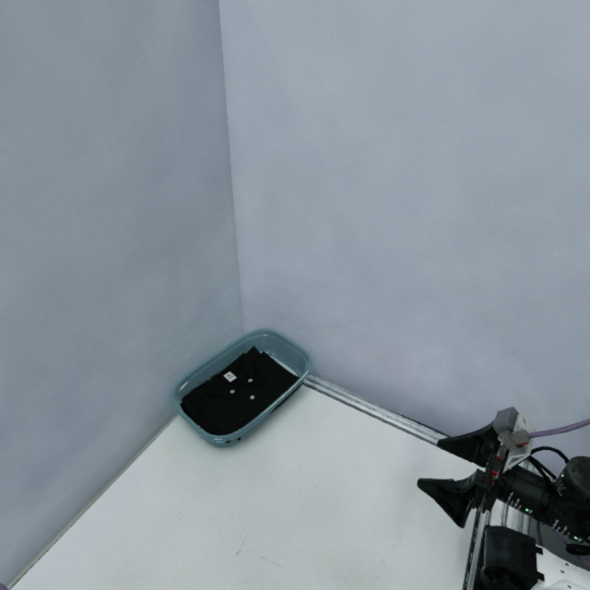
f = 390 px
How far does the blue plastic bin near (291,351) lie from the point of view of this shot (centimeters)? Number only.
108.0

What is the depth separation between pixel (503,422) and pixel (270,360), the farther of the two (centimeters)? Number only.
55.1

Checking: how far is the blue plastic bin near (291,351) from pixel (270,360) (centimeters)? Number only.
6.4

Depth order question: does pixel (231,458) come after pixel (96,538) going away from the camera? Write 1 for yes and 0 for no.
1

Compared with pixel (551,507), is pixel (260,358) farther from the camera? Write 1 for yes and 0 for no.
1

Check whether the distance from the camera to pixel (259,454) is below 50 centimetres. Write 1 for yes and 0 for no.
0

